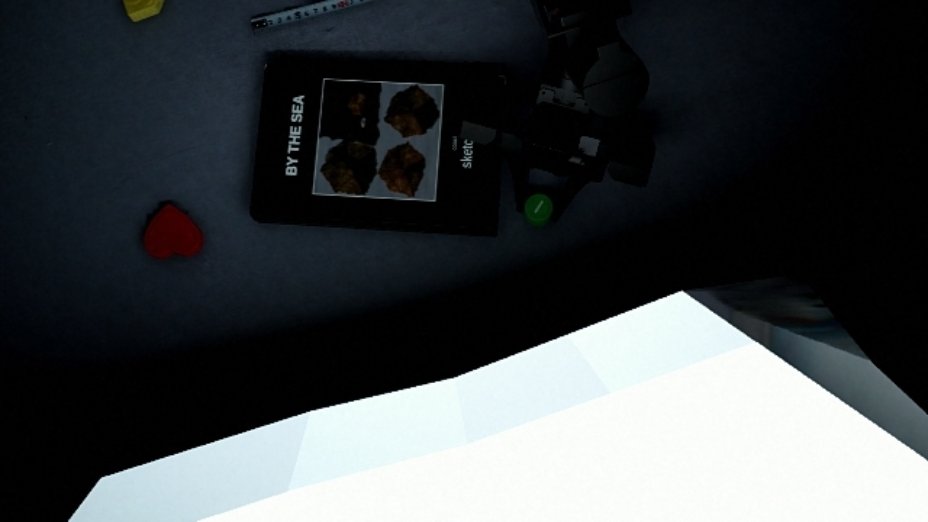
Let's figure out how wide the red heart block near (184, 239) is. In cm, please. 5.3 cm
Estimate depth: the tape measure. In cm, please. 111.6 cm
